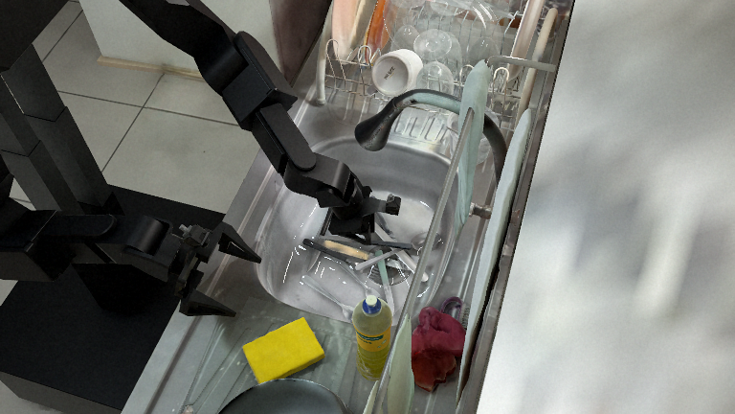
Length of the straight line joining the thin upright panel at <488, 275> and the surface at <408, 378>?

approx. 0.157 m

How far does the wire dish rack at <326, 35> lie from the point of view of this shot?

approx. 1.452 m

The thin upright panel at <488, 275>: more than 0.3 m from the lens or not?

yep

